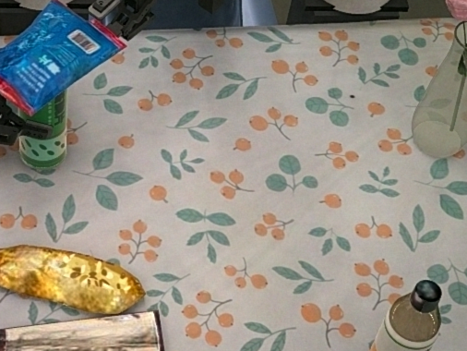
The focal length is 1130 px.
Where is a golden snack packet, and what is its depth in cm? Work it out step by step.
Location: (42, 265)
Opposite edges: (56, 301), (70, 251)
Size in pixels = sqrt((70 - 56)^2 + (301 - 251)^2) = 52 px
Actual size ≈ 6.9 cm
Depth = focal length * actual size / size in pixels = 1130 * 6.9 / 52 = 149.9 cm
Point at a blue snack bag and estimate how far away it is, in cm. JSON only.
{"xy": [24, 65], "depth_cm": 138.4}
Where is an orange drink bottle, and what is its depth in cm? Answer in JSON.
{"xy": [408, 350], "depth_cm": 128.6}
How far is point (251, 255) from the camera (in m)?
1.51
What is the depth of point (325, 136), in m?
1.65
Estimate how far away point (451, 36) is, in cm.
179.4
